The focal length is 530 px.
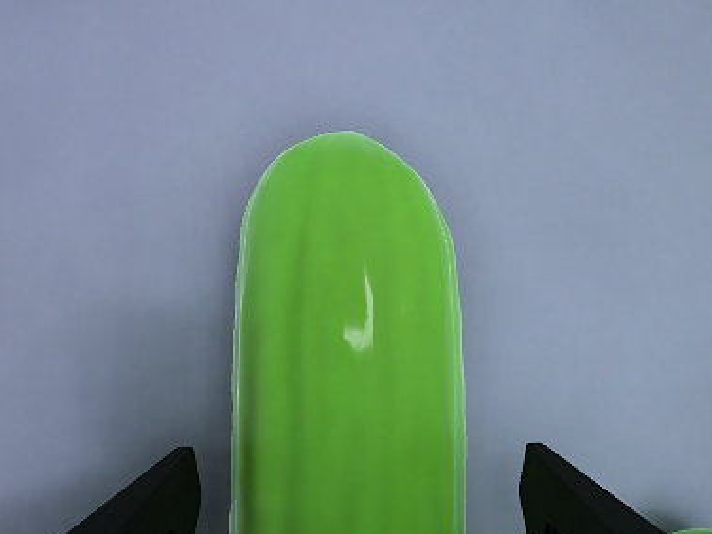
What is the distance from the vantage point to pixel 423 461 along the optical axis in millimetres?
86

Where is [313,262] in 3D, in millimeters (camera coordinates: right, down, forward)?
(-7, -1, 87)

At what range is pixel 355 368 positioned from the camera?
0.276 feet

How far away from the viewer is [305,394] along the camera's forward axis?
3.37 inches

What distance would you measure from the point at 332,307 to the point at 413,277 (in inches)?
0.58

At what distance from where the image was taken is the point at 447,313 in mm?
94

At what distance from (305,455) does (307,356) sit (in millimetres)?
16

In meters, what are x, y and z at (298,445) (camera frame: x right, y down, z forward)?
(-0.009, 0.029, 0.086)

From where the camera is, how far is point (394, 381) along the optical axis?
8.5 centimetres

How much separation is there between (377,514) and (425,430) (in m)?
0.015

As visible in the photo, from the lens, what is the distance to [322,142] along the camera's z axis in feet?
0.325

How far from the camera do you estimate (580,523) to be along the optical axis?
78 mm

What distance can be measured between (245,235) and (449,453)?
5.5 centimetres

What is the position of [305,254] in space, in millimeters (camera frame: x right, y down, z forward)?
(-8, -2, 88)

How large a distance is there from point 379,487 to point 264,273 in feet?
0.133

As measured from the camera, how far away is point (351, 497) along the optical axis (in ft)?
0.271

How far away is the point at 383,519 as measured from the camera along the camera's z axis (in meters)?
0.084
